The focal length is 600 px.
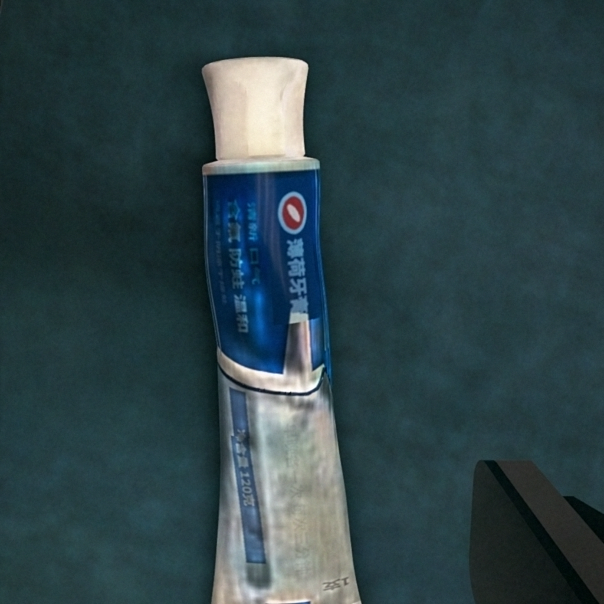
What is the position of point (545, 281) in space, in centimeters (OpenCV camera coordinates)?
(8.6, -0.7, 21.1)

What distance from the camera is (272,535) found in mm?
209

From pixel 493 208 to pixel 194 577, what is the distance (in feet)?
0.584

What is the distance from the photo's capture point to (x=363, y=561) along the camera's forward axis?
0.759 ft

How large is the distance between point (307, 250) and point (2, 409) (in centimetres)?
13.0

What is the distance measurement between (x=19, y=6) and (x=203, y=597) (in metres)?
0.221

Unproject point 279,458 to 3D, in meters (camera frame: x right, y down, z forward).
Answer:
(-0.007, 0.052, 0.198)

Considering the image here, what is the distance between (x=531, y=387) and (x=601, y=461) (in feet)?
0.133

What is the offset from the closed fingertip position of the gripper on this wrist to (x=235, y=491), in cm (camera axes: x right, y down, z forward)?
(-1.2, 3.4, 11.8)

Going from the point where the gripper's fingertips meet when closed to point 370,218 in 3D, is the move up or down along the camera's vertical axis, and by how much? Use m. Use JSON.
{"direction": "up", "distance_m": 0.061}

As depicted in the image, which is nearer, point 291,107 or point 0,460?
point 291,107

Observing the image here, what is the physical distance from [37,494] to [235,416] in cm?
9.1

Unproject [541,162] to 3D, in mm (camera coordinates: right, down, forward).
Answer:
(82, -47, 204)

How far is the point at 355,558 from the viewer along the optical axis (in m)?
0.231

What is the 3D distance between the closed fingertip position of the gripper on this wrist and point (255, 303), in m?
0.094

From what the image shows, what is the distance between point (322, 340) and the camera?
19.1 centimetres

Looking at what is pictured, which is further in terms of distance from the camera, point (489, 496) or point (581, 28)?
point (581, 28)

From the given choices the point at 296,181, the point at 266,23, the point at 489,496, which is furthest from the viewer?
the point at 266,23

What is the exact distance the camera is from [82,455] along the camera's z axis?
22.3 centimetres

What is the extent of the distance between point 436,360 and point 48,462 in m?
0.148

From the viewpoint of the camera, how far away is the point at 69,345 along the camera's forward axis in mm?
216

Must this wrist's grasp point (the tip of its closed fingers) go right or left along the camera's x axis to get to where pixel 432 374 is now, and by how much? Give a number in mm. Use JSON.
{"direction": "right", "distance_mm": 58}

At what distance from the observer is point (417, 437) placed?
222mm

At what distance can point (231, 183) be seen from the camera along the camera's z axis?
17.1cm

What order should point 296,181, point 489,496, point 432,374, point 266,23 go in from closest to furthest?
point 489,496, point 296,181, point 266,23, point 432,374

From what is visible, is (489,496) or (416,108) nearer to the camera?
(489,496)

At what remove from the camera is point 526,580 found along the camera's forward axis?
0.067 metres
